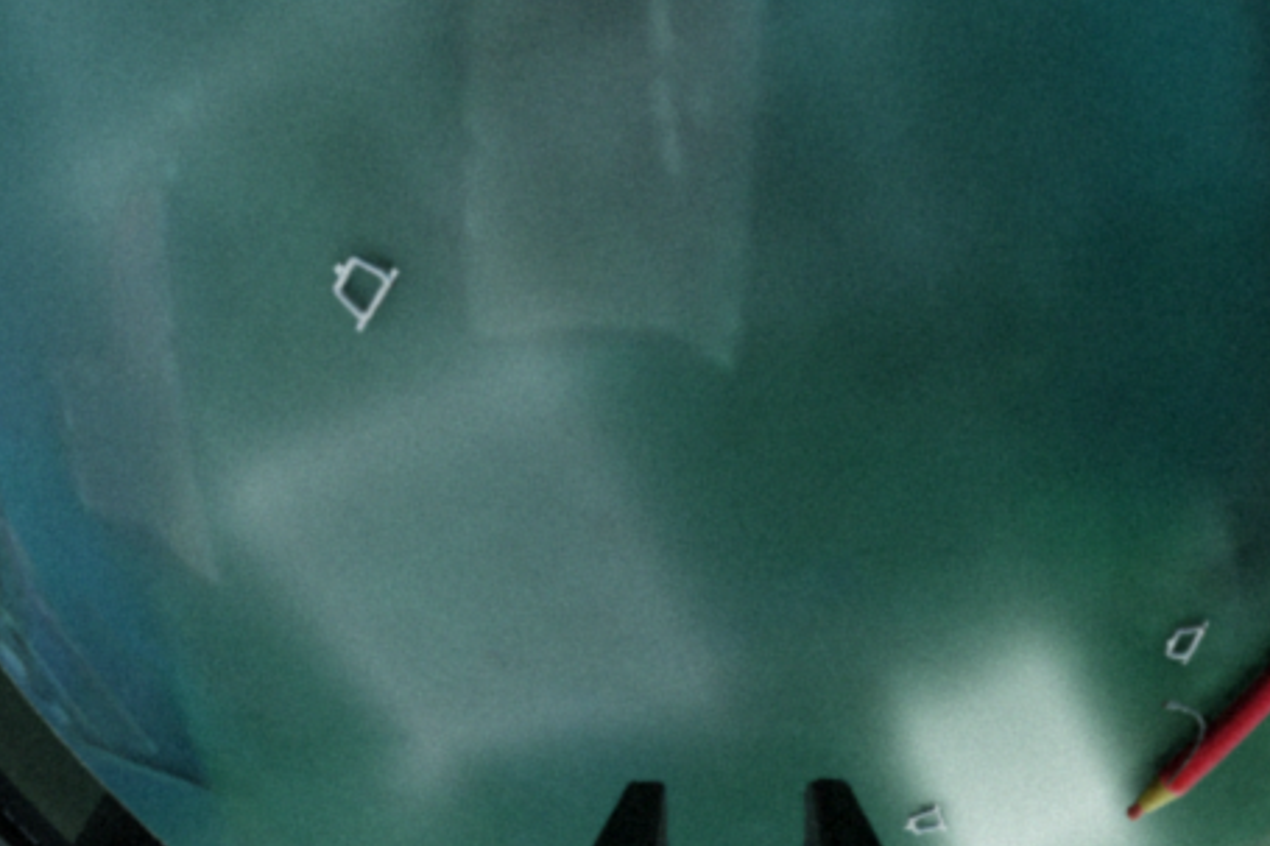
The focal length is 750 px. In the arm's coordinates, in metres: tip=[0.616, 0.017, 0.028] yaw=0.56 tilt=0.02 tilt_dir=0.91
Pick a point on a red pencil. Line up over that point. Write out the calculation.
Red pencil: pixel (1218, 744)
Spot straight below the gripper: (732, 601)
Gap right in the picture: about 0.122 m
Gap up in the picture: about -0.043 m
Picture right, in the arm's axes = (cos(yaw), sin(yaw)) = (cos(0.56), sin(0.56)) = (0.847, 0.531)
Picture up, in the arm's axes = (-sin(yaw), cos(yaw)) = (-0.531, 0.847)
Move = gap right * picture right + gap up * picture up = 0.122 * (0.847, 0.531) + (-0.043) * (-0.531, 0.847) = (0.126, 0.028) m
New position = tip + move = (0.616, 0.017) + (0.126, 0.028) = (0.742, 0.045) m
Length of the move = sqrt(0.126^2 + 0.028^2) = 0.129 m
Lined up to begin with (within 0.02 m)? 0.129 >= 0.02, so no
